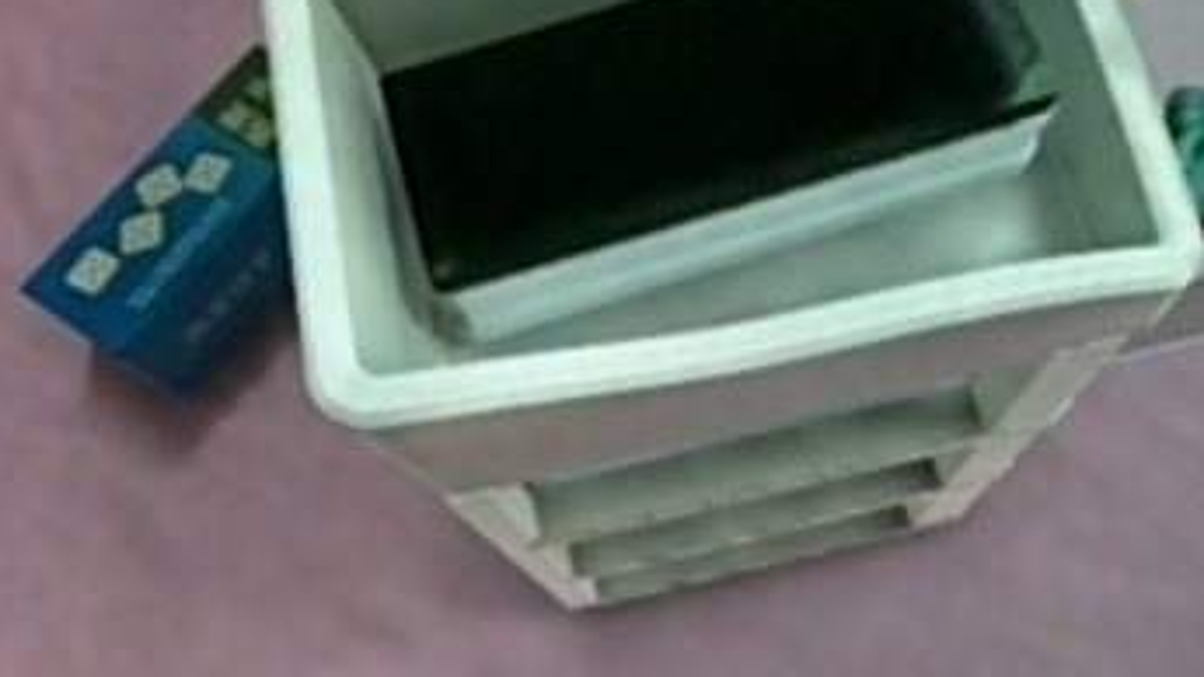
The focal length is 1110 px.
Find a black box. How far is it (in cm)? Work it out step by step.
Position in the image: (588, 116)
Opposite edges: (412, 214), (1029, 27)
Size in pixels = sqrt((1029 - 412)^2 + (214 - 27)^2) = 645 px
True size ≈ 11.9 cm
Depth = focal length * true size / size in pixels = 1110 * 11.9 / 645 = 20.5 cm
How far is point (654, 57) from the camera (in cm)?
21.1
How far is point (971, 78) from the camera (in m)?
0.20
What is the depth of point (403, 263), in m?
0.22
